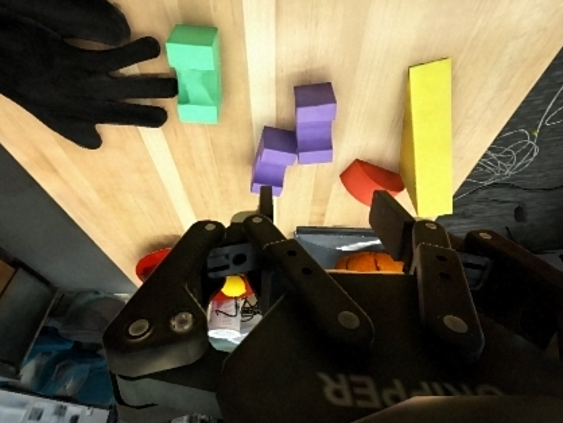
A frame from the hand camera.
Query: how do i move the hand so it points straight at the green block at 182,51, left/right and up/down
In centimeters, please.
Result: 9.8 centimeters left, then 8.2 centimeters up.
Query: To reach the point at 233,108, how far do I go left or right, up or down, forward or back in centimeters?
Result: 6.7 centimeters left, then 2.9 centimeters up, then 16.3 centimeters forward.
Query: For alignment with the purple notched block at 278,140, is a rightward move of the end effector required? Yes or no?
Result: No.
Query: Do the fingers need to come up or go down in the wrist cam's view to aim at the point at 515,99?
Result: Up.
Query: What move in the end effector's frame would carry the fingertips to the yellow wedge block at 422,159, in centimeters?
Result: 13.2 centimeters right, then 2.0 centimeters down, then 13.7 centimeters forward.
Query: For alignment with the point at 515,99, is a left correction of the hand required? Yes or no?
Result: No.
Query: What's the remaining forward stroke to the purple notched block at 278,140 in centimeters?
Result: 15.4 centimeters.
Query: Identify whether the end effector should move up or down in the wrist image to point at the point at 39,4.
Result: Up.
